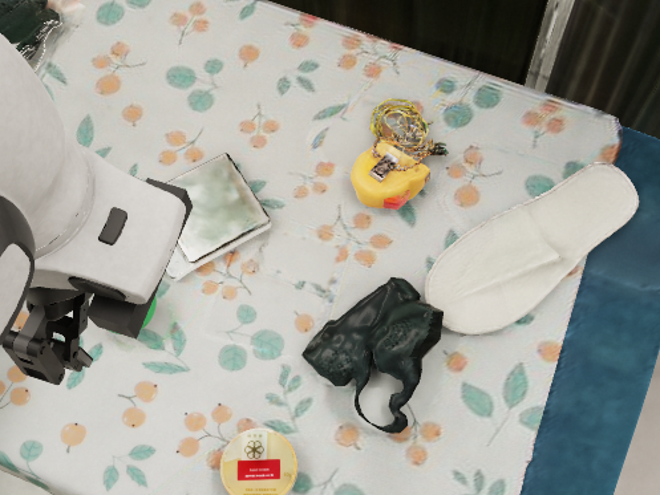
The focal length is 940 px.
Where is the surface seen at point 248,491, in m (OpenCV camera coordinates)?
(-0.077, 0.234, 0.899)

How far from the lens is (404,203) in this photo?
40.16 inches

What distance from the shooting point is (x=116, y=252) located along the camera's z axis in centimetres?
52.1

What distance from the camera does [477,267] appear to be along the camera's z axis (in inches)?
39.15

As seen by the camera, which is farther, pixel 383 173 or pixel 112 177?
pixel 383 173

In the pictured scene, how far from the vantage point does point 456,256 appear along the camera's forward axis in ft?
3.290

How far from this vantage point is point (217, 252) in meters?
1.009

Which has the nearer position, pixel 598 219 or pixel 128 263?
pixel 128 263

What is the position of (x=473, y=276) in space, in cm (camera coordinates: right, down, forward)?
(15.3, 3.1, 98.7)

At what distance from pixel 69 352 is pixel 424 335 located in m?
0.391

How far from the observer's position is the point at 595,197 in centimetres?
102.6

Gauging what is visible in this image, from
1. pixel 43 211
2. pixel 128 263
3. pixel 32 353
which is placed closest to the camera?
pixel 43 211

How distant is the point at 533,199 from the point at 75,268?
63.0cm

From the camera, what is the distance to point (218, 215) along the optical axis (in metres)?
1.018

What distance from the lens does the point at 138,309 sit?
0.547 meters

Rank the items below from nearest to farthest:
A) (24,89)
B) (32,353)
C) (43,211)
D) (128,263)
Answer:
(24,89) < (43,211) < (128,263) < (32,353)

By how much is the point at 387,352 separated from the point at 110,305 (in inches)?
16.65

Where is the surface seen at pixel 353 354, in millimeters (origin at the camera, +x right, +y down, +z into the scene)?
(25, 110, 952)

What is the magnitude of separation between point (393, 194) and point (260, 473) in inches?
12.70

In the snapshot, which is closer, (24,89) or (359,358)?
(24,89)

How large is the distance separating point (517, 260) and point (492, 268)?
2.9 cm

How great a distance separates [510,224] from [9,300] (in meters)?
0.664

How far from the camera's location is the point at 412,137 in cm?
106.1
